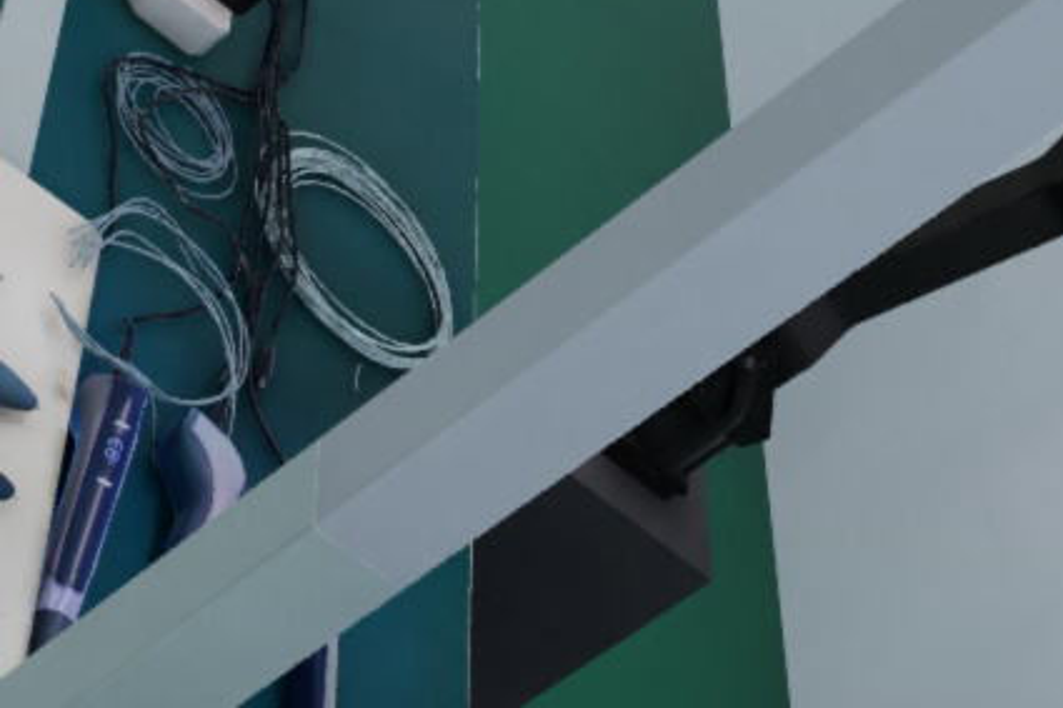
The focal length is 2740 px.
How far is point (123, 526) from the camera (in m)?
1.283
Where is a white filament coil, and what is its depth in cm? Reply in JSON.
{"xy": [323, 163], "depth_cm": 161.2}
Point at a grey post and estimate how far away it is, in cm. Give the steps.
Location: (674, 256)
Endpoints: (562, 255), (667, 404)
Size in the image = sqrt((667 - 562)^2 + (404 - 255)^2) = 182 px
Physical size ≈ 5.6 cm
Depth = focal length * physical size / size in the image = 2740 * 5.6 / 182 = 84.3 cm
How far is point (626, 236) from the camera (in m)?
0.817
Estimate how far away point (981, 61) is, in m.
0.746
